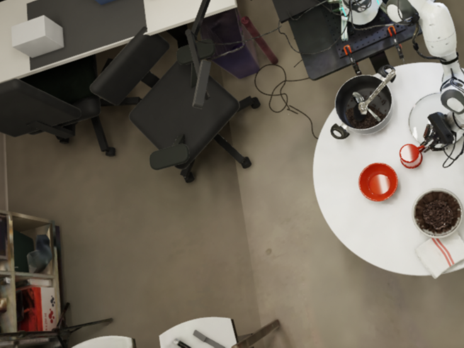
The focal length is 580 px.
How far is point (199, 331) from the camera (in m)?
2.81
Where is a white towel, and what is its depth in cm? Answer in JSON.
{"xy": [446, 249], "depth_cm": 227.8}
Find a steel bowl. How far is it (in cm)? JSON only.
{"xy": [447, 195], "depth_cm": 229.6}
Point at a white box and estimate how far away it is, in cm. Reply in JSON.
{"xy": [46, 35], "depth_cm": 292.3}
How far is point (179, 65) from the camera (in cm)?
318.2
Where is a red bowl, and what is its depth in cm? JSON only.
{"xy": [386, 180], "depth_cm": 242.7}
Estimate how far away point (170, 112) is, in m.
3.13
